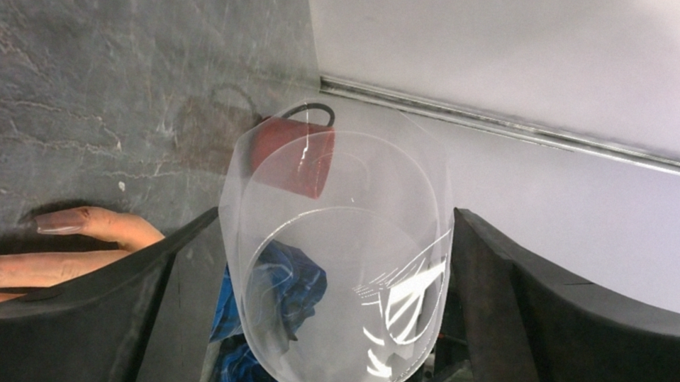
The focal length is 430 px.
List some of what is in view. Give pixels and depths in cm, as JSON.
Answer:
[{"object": "clear glass", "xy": [367, 208], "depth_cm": 11.2}]

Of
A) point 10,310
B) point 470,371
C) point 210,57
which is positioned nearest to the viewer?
point 10,310

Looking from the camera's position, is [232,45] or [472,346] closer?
[472,346]

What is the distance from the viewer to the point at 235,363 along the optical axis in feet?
2.08

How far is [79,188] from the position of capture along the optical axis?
0.23 m

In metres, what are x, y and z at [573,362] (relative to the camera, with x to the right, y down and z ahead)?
(0.040, 0.030, 0.075)

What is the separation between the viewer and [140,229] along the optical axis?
25.6cm

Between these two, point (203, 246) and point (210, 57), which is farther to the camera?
point (210, 57)

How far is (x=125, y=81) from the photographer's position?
0.25 meters

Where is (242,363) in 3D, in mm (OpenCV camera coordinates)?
(-148, 261, 650)

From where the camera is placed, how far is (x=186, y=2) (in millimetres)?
295

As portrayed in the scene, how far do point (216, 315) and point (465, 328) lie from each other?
255mm

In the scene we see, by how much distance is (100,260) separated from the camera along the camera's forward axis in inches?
8.62

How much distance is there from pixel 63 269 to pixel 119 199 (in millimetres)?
83

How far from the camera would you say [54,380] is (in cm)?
6.1

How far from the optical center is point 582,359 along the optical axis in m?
0.07

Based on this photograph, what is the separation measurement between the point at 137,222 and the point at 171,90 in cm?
10.2

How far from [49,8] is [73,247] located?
0.12m
